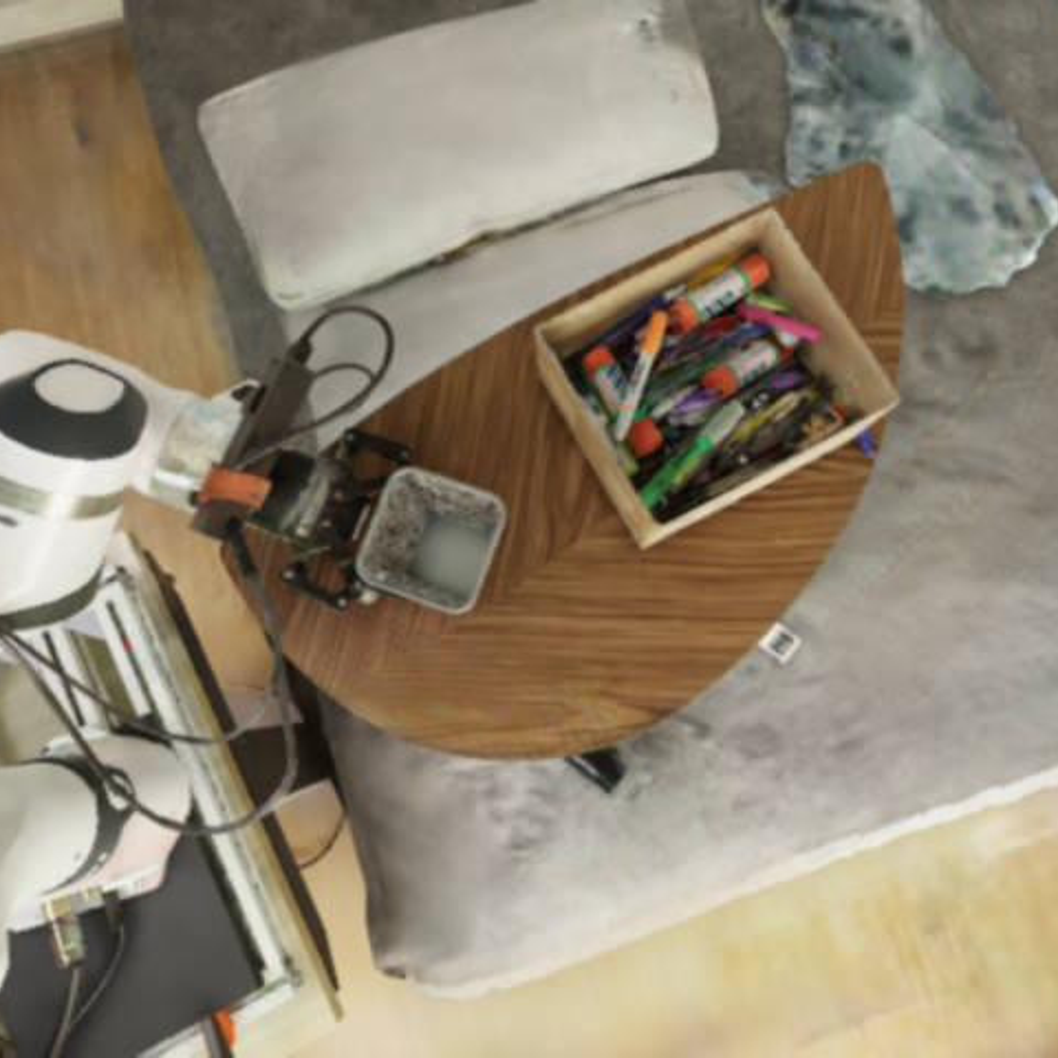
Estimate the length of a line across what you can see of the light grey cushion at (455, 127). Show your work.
True size ≈ 70.3 cm
Endpoints: (233, 211), (696, 38)
Apparent size = √((696 − 233)² + (211 − 38)²) = 494 px
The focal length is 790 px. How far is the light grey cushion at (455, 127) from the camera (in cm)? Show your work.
Distance = focal length × true size / apparent size = 790 × 70.3 / 494 = 112.4 cm
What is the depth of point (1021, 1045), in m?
1.521
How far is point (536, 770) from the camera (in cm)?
114.6
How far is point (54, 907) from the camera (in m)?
0.758
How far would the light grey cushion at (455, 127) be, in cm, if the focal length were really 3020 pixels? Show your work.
Distance = focal length × true size / apparent size = 3020 × 70.3 / 494 = 429.8 cm
